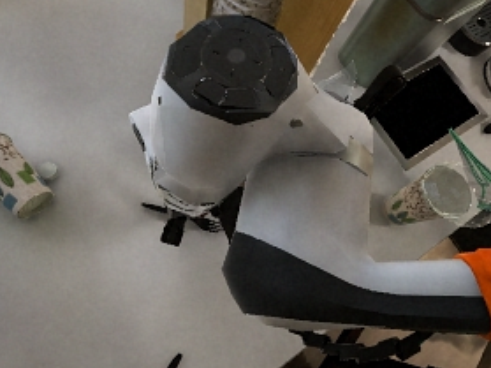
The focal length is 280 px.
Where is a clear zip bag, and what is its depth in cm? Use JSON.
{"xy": [442, 198], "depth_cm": 42.5}
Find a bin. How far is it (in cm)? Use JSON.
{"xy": [428, 4], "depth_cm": 44.8}
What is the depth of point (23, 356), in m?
0.41
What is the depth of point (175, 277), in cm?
46.6
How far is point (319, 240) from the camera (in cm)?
17.0
